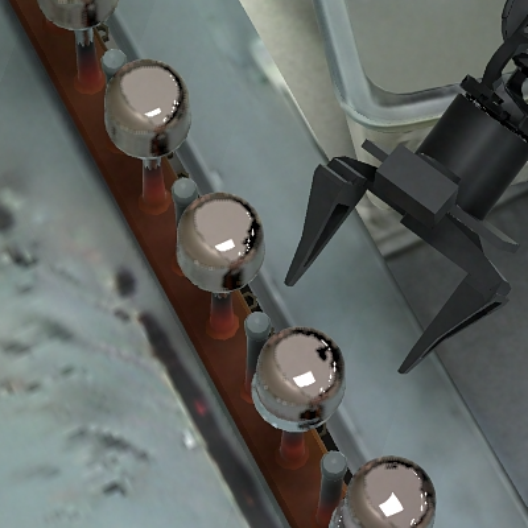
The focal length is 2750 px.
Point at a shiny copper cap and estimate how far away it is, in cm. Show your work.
Location: (293, 375)
Endpoints: (289, 419), (314, 328)
Span in the image = √((314 − 289)² + (419 − 328)²) = 94 px
Physical span ≈ 5.8 cm
Depth = focal length × physical span ÷ span in the image = 2750 × 5.8 ÷ 94 = 169.7 cm
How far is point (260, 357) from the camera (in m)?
1.658
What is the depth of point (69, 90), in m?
1.922
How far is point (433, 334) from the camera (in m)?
1.625
